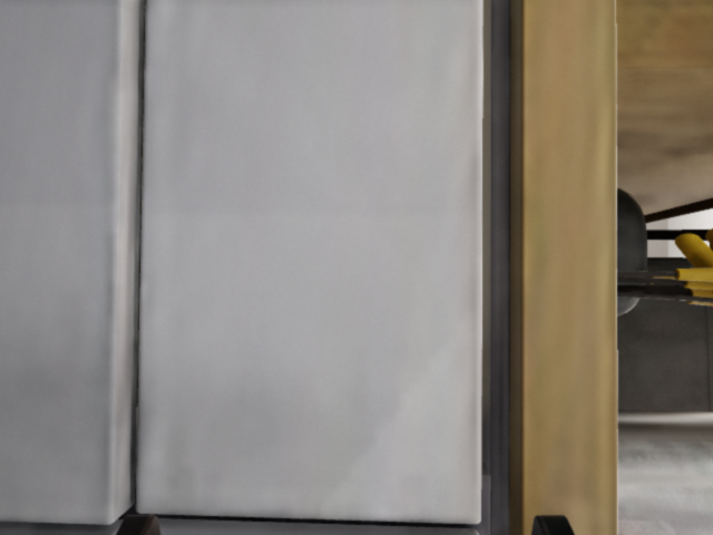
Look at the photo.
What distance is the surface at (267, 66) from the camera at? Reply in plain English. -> The distance between the lens and the surface at (267, 66) is 8.1 inches.
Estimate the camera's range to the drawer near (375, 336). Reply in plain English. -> The distance from the camera to the drawer near (375, 336) comes out to 7.9 inches.
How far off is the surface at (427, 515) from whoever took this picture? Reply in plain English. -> The camera is separated from the surface at (427, 515) by 7.8 inches.
